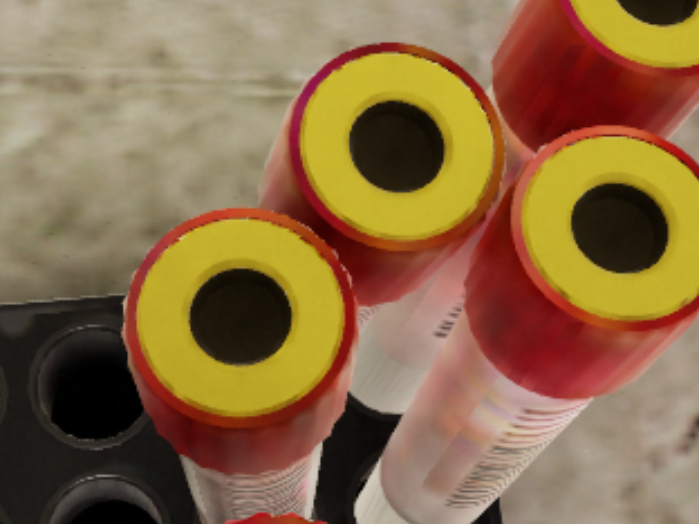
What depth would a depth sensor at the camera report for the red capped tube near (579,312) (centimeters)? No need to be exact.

10

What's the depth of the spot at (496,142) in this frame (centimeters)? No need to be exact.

10

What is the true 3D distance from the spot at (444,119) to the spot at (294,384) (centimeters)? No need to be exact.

2

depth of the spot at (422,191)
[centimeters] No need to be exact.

10

